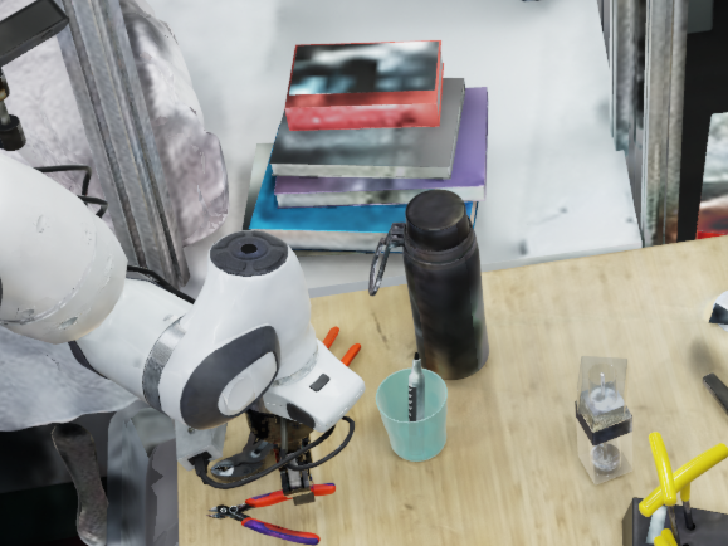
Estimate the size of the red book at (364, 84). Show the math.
Physical span ~ 19.5 cm
Edges: (287, 87), (442, 83)
Span in the image = sqrt((442 - 287)**2 + (87 - 83)**2) = 155 px
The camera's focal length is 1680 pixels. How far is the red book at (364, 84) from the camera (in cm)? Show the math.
Distance = focal length * physical span / span in the image = 1680 * 19.5 / 155 = 211.4 cm
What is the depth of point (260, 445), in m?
1.837
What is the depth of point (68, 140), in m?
2.171
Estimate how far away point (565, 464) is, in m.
1.821
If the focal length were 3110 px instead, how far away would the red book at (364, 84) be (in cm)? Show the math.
Distance = focal length * physical span / span in the image = 3110 * 19.5 / 155 = 391.3 cm
